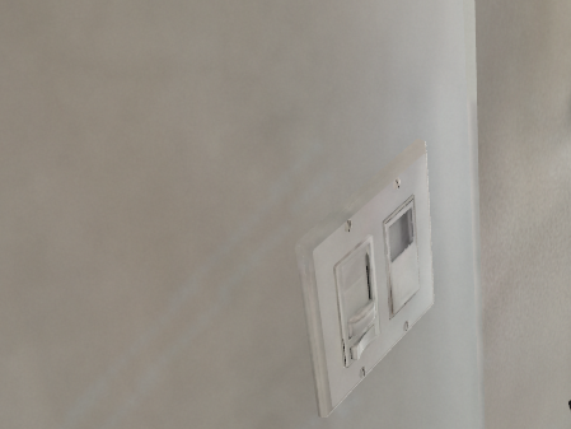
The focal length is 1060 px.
Q1. Is the rectangular panel at pixel <405, 262> less than 1000 millimetres out from the lens? Return a boolean.
A1. true

Q2. Pixel <494, 74> is how far from the camera (millimeters)? Tell me briefly.
A2. Close to 442 millimetres.

Q3. Looking at this photo, what's the depth of pixel <541, 79> (millimeters)? Answer in a sentence.
A3. The camera is 452 millimetres from pixel <541, 79>.

